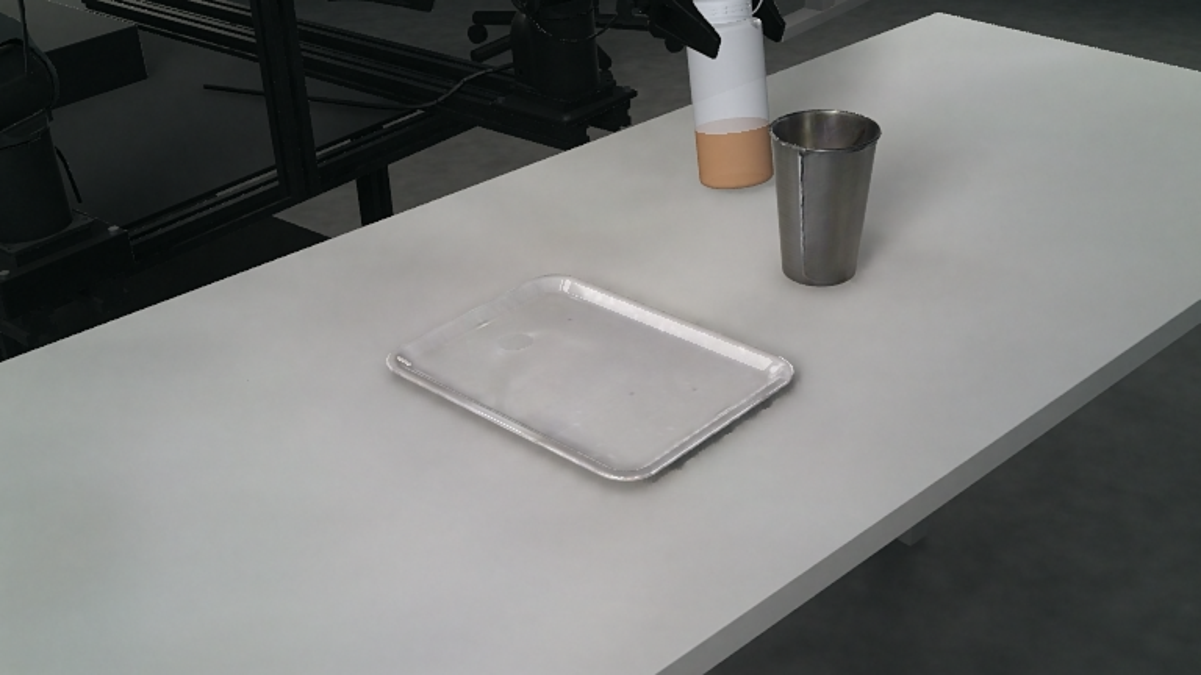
* **gripper opening for the steel cup at (x=809, y=221):** 2.8 in
* **the steel cup at (x=809, y=221) length:** 5.6 in
* **depth reading for the tray:** 39.6 in
